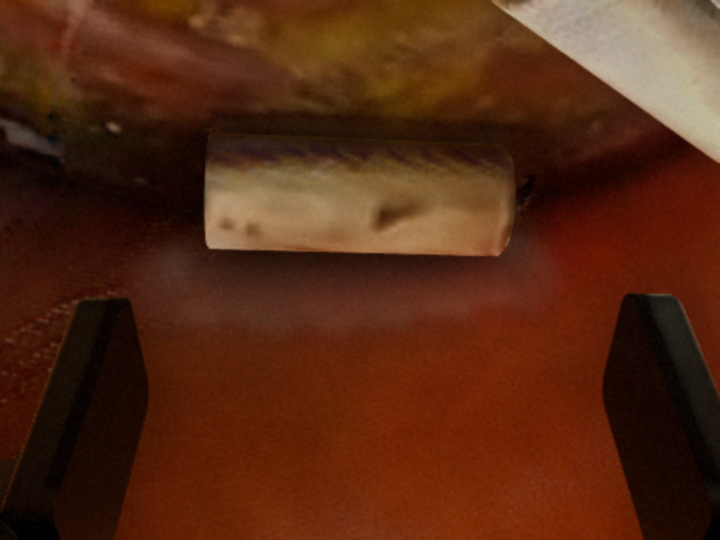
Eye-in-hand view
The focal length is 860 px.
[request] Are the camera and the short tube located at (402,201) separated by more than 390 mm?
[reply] No
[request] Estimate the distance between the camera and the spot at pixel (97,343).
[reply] 111 mm.
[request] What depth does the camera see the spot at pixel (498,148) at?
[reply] 165 mm.
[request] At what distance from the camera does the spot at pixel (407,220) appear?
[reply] Roughly 159 mm.
